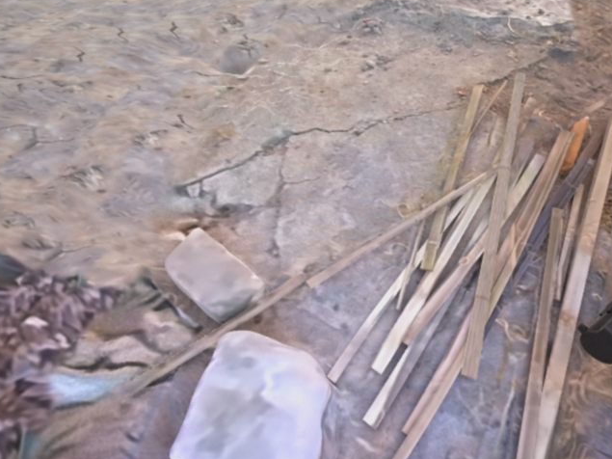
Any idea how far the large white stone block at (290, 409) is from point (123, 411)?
distance from the large white stone block at (290, 409) to point (123, 411) is roughly 288 millimetres
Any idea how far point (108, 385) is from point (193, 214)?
distance from point (108, 385) to point (193, 214) is roughly 452 millimetres
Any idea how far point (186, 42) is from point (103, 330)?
distance from point (186, 42) to point (103, 330) is roughly 1222 millimetres
